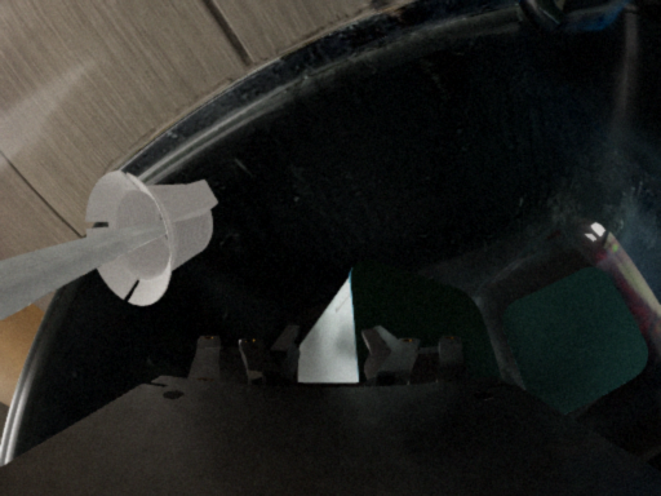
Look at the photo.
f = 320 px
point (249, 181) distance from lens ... 27 cm.
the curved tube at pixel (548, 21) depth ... 13 cm.
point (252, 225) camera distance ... 30 cm.
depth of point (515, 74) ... 21 cm.
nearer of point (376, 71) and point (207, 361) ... Point (207, 361).
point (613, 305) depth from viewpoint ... 22 cm.
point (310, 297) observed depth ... 37 cm.
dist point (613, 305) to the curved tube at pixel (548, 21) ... 25 cm.
